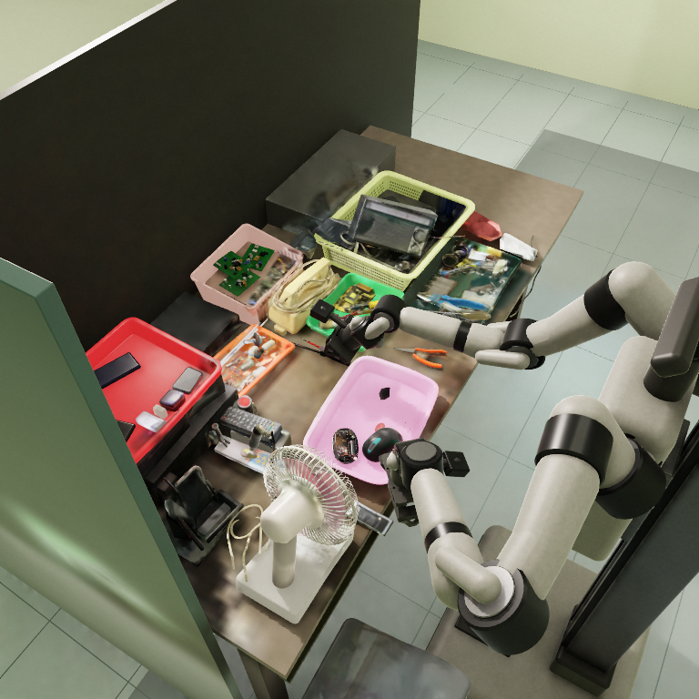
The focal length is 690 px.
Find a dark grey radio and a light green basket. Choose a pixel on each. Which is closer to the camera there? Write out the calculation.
Dark grey radio: pixel (372, 215), depth ~ 174.8 cm
Light green basket: pixel (406, 185), depth ~ 200.9 cm
Compare the depths: 174.8 < 200.9
Answer: dark grey radio
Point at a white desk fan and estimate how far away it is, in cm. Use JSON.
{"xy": [313, 505], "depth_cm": 117.9}
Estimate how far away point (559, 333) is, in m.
1.226
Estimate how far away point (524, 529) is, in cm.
80.7
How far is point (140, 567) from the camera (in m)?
1.016
